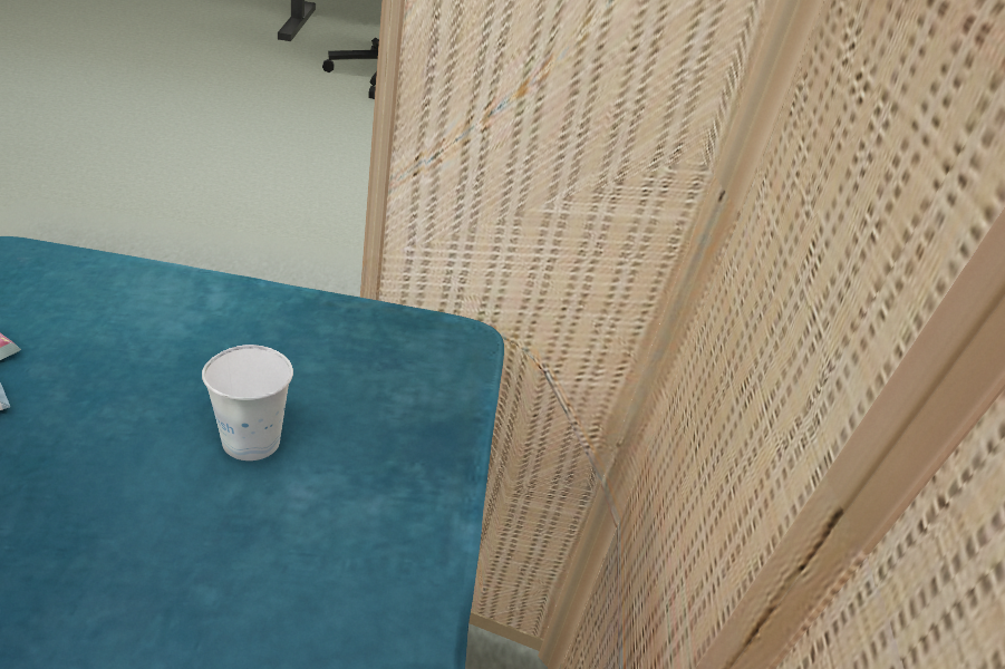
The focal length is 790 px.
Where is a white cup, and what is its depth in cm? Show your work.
Position in the image: (245, 377)
Endpoints: (239, 345), (271, 453)
Size in pixels = sqrt((271 - 239)^2 + (453 - 345)^2) = 113 px
True size ≈ 11.1 cm
Distance from the camera = focal length * true size / size in pixels = 790 * 11.1 / 113 = 77.6 cm
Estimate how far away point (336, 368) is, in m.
0.906
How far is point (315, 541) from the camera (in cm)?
71.3
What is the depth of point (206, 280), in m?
1.011
